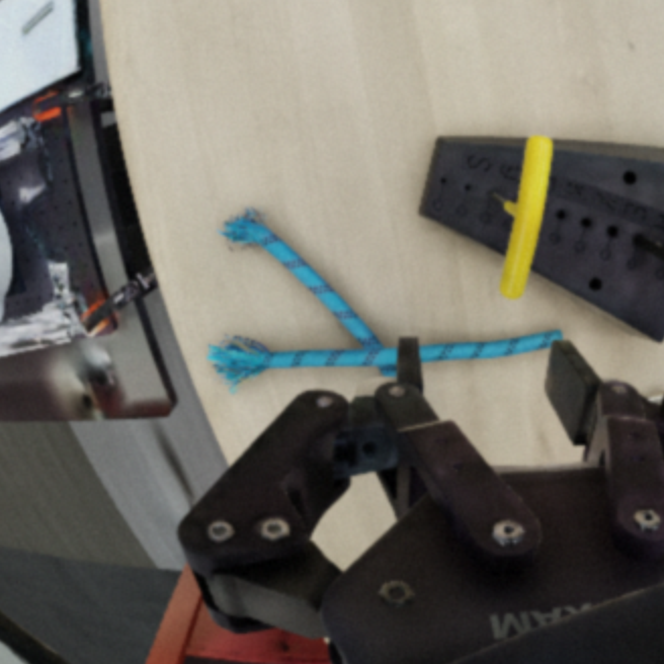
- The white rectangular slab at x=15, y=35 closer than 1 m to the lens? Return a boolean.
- True
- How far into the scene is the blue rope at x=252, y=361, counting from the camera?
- Its depth is about 0.362 m.
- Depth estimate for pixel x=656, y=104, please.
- About 0.252 m from the camera.
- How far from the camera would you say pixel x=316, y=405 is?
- 0.115 m from the camera.
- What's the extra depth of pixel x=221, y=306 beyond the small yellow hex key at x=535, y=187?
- 0.181 m farther.
